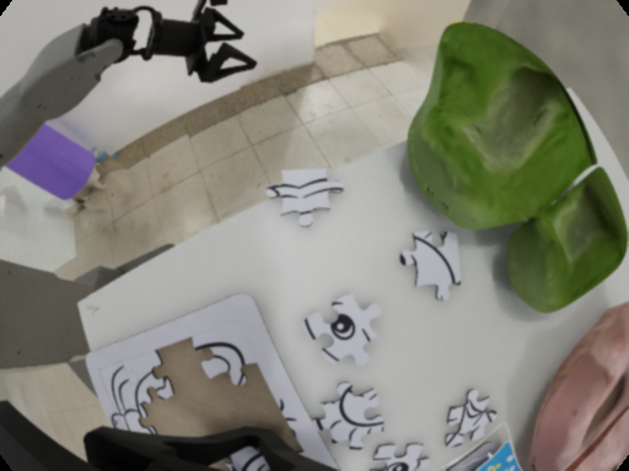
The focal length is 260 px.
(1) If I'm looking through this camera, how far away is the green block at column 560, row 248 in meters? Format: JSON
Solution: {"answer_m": 0.086}
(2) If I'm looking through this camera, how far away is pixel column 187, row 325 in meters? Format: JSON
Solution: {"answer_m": 0.120}
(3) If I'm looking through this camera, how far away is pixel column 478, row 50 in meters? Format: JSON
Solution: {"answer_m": 0.092}
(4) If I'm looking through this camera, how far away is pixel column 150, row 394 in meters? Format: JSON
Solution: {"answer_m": 0.110}
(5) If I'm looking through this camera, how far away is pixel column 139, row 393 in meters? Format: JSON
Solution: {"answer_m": 0.108}
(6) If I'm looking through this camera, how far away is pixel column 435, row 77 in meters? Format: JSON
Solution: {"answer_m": 0.124}
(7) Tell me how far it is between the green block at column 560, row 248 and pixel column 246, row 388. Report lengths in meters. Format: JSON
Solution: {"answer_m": 0.169}
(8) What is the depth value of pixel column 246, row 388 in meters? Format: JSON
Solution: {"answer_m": 0.114}
